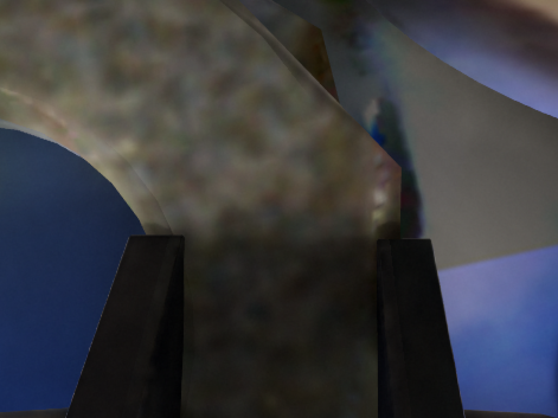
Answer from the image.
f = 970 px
How far away from the viewer does pixel (166,2) sit, in centimetres? A rough figure will do.
Answer: 12 cm.
Estimate depth: pixel (233,332). Give it in centimetres. A rough figure will do.
Answer: 12 cm.
Give the depth of pixel (306,82) relative to the camera. Give it in centimetres. A rough figure will do.
Answer: 12 cm.
Checking: how far is pixel (233,49) from my camera right now, in centimetres? A rough figure will do.
Answer: 12 cm.
How far away does pixel (496,84) sit from the point where this was shot, in centimetres? A rough figure will do.
Answer: 13 cm.
